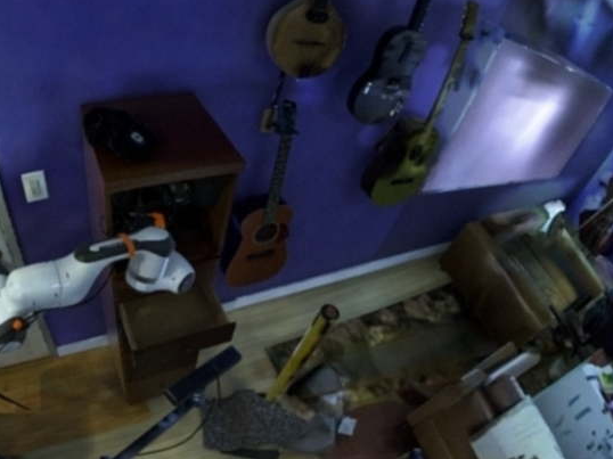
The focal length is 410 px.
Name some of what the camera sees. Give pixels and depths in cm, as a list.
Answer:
- mandolin [316,31]: 123.4 cm
- yellow post [302,351]: 155.4 cm
- acoustic guitar [267,229]: 184.4 cm
- black cap [123,145]: 89.9 cm
- black guitar [383,97]: 155.6 cm

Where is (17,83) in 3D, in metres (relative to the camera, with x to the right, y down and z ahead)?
(-0.785, -0.459, 0.927)

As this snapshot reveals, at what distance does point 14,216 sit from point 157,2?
0.893 m

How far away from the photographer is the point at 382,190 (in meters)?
2.017

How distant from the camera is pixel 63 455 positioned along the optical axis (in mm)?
1537

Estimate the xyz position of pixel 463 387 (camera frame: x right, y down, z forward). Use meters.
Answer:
(0.826, 0.753, 1.894)

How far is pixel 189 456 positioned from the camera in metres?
1.775

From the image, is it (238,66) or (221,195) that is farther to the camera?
(238,66)

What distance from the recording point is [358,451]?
2077 millimetres

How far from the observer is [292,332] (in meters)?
2.516

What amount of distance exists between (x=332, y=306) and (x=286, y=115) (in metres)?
0.702

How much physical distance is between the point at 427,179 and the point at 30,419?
247.9 centimetres

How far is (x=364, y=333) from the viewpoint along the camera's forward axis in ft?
8.796

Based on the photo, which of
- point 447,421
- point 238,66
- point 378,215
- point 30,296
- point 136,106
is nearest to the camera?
point 30,296

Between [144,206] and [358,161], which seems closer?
[144,206]

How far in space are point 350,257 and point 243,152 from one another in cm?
140.5

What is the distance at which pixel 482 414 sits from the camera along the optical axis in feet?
5.590

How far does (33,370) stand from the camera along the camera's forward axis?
1777mm
